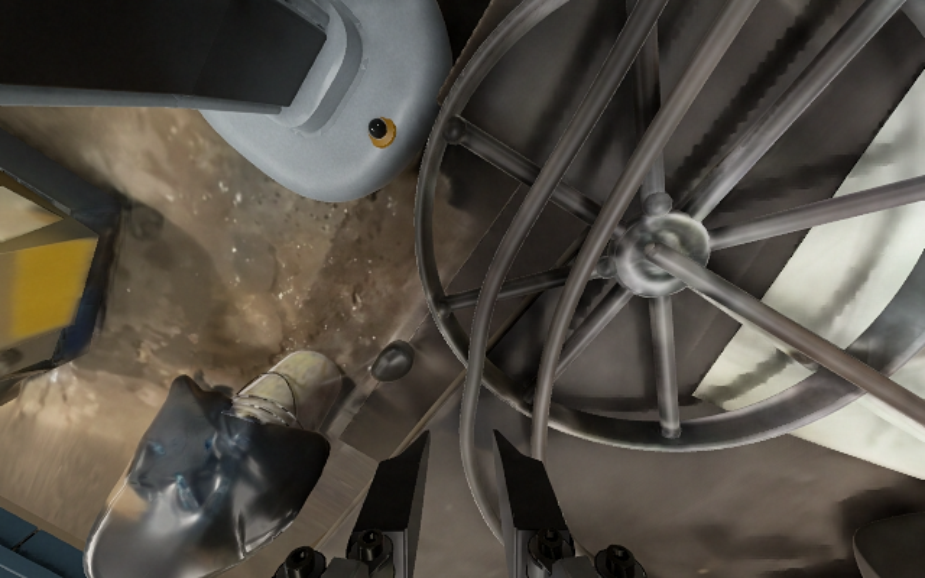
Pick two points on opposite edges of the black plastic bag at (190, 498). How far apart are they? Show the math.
True size ≈ 37.0 cm
Edge pixels: (128, 463), (270, 543)
Size in the image = √((270 - 128)² + (543 - 463)²) = 163 px
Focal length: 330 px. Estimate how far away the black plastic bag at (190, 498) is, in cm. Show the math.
Depth = focal length × true size / size in the image = 330 × 37.0 / 163 = 74.9 cm
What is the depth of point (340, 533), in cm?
19.8
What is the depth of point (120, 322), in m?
1.333
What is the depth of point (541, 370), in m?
0.118
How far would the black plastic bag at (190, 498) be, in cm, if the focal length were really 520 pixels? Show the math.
Depth = focal length × true size / size in the image = 520 × 37.0 / 163 = 118.0 cm
